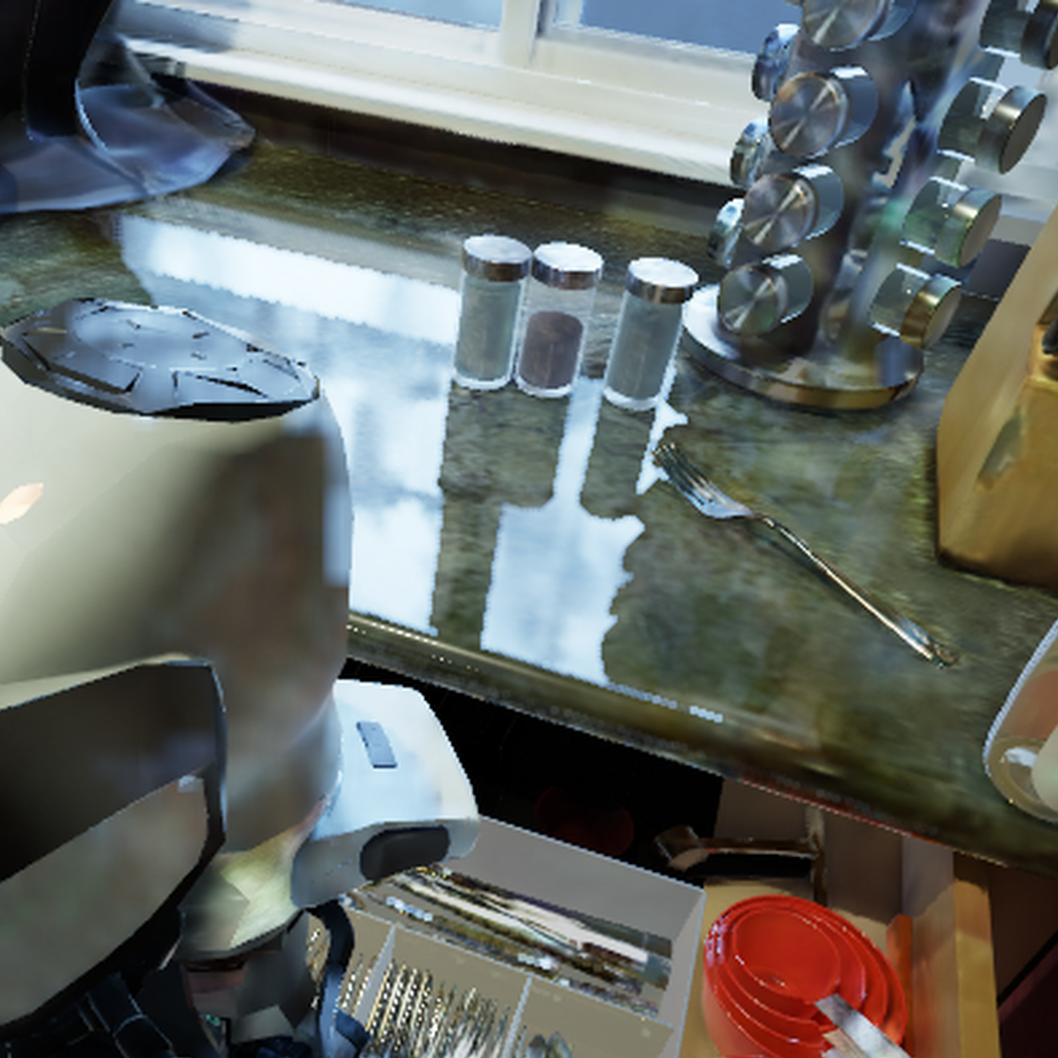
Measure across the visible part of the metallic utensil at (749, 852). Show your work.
Physical size ≈ 10.0 cm
Endpoints: (647, 852), (819, 852)
Size in pixels = 819 − 647 = 172 px
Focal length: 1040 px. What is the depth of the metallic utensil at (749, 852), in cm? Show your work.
Distance from the camera = focal length × physical size / size in pixels = 1040 × 10.0 / 172 = 60.5 cm
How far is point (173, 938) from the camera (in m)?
0.278
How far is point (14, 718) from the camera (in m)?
0.192
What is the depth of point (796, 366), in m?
0.727
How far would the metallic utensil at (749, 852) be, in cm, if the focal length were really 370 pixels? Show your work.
Distance from the camera = focal length × physical size / size in pixels = 370 × 10.0 / 172 = 21.5 cm
